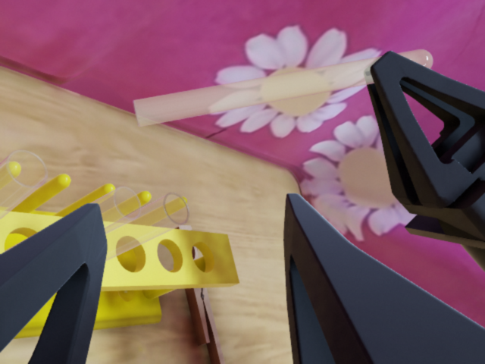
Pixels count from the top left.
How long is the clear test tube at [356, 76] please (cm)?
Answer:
close to 12.1cm
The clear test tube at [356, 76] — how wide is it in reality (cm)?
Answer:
It measures about 1.3cm.
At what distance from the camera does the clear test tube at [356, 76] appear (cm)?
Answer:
The depth is 25.3cm.
